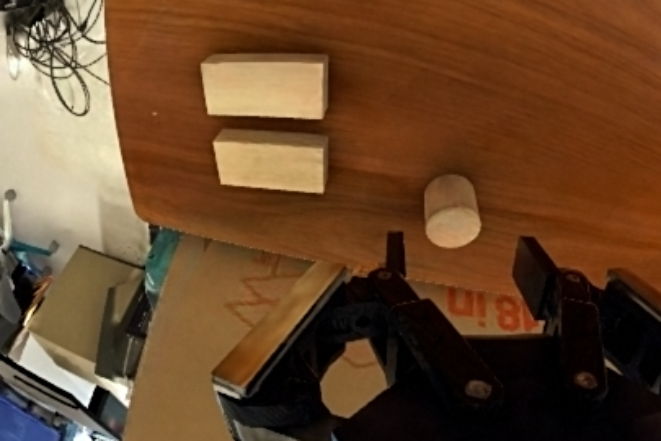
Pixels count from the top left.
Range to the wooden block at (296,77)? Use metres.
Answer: 0.157
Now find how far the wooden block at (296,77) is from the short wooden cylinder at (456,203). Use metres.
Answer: 0.098
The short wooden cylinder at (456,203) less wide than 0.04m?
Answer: Yes.
